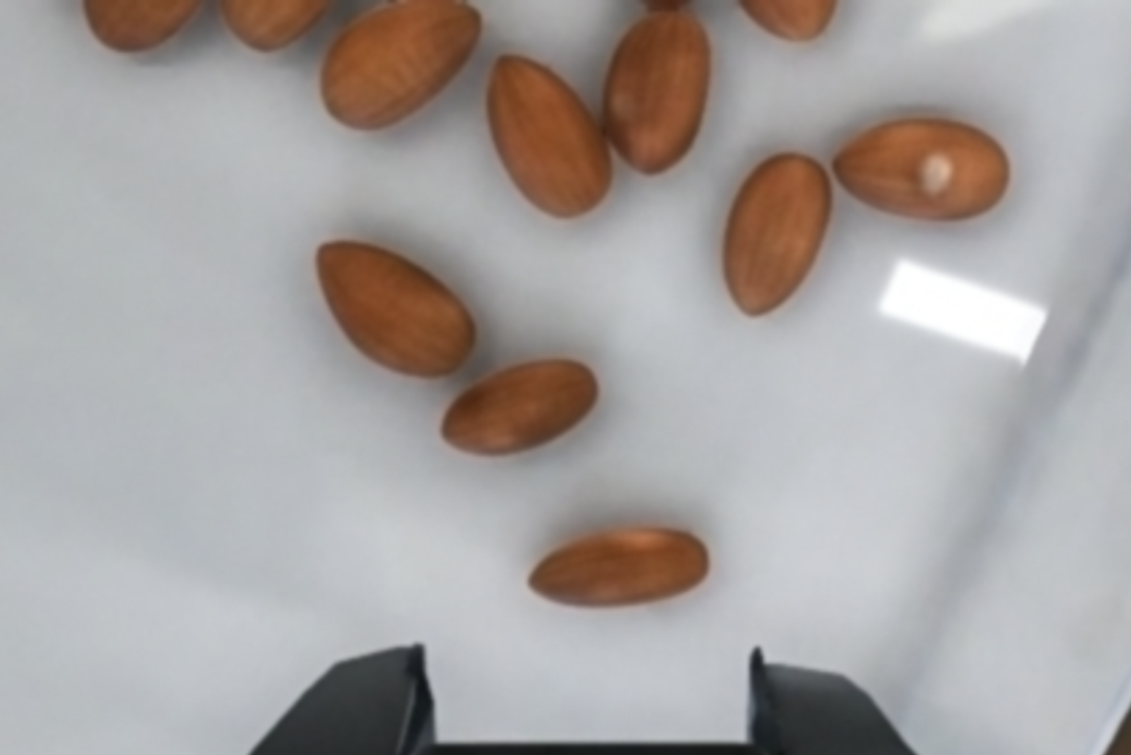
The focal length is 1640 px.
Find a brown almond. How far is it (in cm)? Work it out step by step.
Pixel: (623, 573)
Opposite edges: (534, 568), (710, 568)
Size in pixels = 710 − 534 = 176 px
Physical size ≈ 2.3 cm
Depth = focal length × physical size / size in pixels = 1640 × 2.3 / 176 = 21.4 cm
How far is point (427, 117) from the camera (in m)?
0.195
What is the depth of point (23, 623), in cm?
22.2
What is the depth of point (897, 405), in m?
0.210
